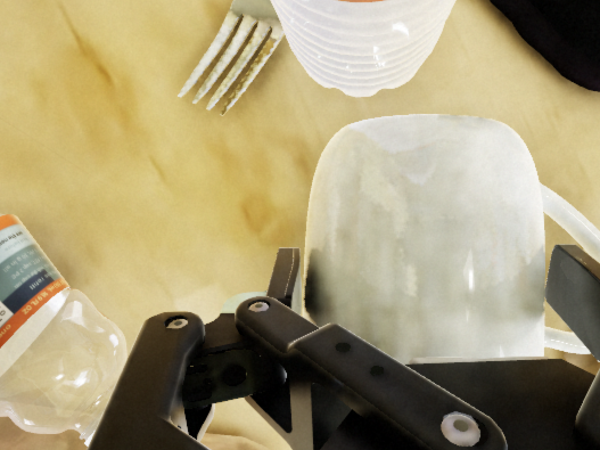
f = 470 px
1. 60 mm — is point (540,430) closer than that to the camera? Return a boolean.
False
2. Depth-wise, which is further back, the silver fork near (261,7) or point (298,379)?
The silver fork near (261,7).
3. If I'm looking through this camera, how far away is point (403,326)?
124 mm.
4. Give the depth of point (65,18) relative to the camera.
216 mm.
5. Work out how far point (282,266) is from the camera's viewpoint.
141 mm.
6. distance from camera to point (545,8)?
182 mm.
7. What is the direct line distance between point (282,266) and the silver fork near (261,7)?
122 mm.
